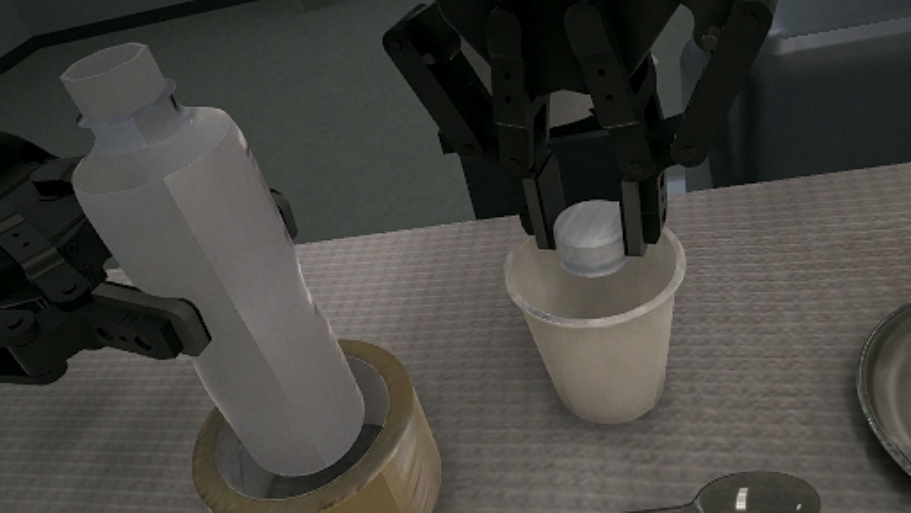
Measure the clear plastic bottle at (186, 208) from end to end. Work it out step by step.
Physical span ≈ 17.4 cm
Edges: (86, 57), (347, 450)
Span in pixels = √((347 − 86)² + (450 − 57)²) = 472 px
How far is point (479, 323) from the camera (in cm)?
40.5
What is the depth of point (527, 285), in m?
0.327
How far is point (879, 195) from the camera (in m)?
0.412
